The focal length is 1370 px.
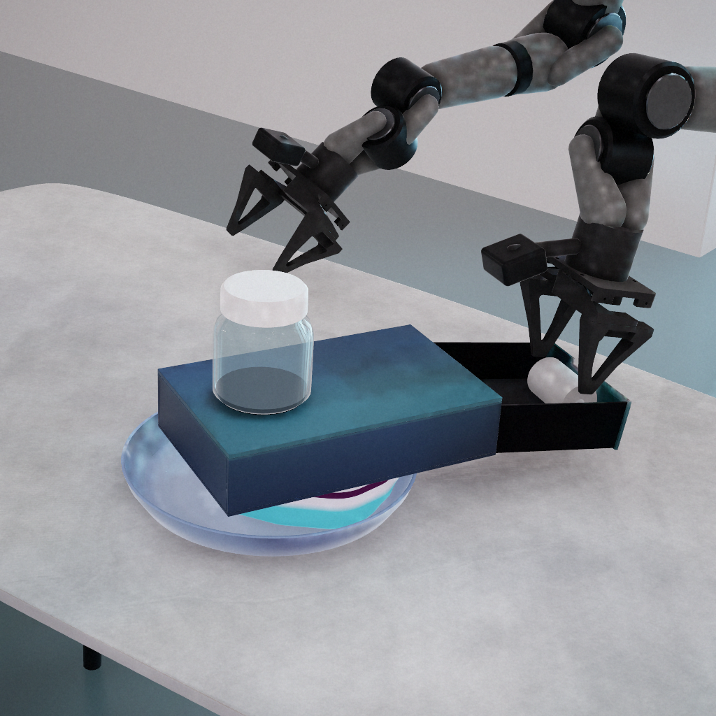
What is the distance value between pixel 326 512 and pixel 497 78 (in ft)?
2.28

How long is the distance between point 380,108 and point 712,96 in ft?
1.55

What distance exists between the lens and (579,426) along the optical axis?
1.18 meters

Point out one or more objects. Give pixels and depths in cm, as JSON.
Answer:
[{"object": "clear jar", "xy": [268, 377], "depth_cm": 105.0}]

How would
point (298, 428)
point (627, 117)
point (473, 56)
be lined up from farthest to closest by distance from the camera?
point (473, 56) → point (627, 117) → point (298, 428)

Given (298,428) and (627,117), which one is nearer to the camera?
(298,428)

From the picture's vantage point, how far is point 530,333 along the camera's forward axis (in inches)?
49.22

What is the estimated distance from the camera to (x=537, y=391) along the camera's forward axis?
125.1 centimetres

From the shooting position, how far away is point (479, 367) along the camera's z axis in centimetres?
127.1

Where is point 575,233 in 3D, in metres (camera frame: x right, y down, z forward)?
(0.188, -0.107, 1.183)

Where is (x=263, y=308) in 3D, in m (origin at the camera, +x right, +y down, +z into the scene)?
(-0.071, -0.038, 1.029)

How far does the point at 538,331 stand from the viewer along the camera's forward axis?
1249 millimetres

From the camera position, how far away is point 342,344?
3.918ft

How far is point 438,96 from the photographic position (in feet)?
5.08

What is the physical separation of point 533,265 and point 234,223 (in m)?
0.53

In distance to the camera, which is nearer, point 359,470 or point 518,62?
point 359,470

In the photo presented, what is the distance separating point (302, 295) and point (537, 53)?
71.2 centimetres

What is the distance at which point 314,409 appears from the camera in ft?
3.56
